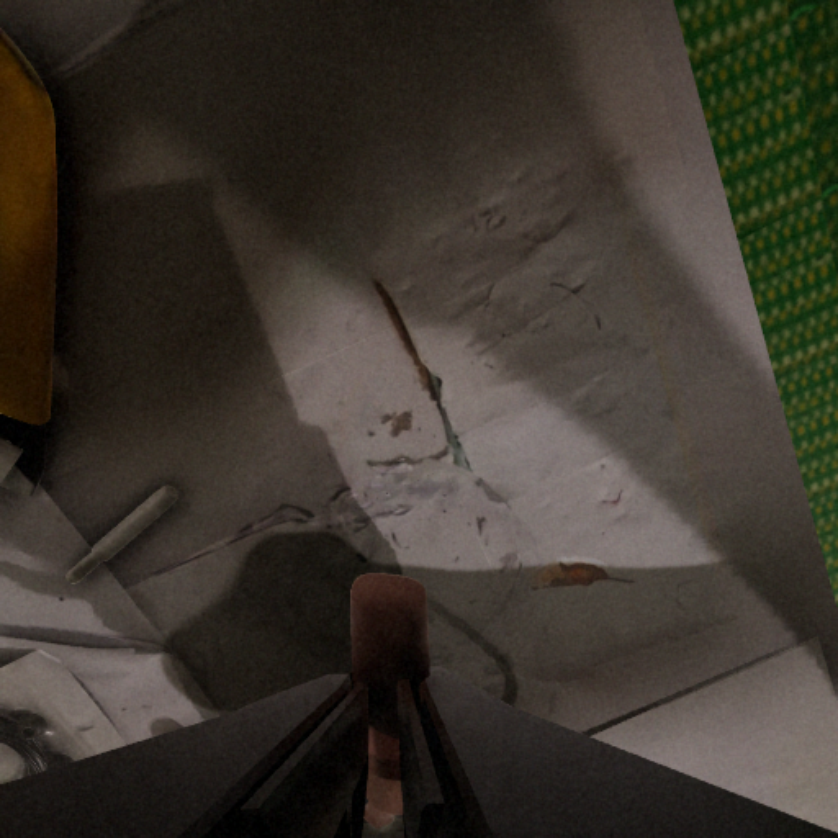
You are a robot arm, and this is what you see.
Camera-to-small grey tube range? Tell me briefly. I'd say 0.269 m.
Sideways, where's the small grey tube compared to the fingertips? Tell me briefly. About 0.119 m left, I think.
